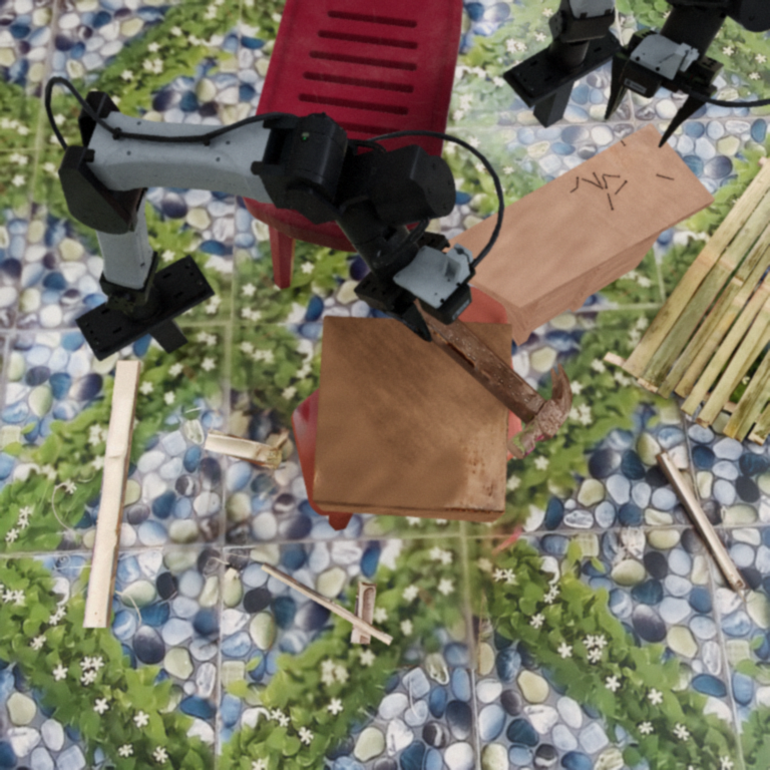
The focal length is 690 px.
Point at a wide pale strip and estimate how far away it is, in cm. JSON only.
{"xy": [114, 448], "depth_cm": 119.0}
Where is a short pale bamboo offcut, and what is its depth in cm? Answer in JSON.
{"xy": [253, 447], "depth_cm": 118.8}
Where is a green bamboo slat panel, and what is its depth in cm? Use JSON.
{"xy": [749, 354], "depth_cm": 122.6}
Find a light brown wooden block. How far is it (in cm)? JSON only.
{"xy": [551, 253], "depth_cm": 106.2}
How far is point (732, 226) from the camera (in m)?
1.298
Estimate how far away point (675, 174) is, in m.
1.099
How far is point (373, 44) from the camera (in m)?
1.061
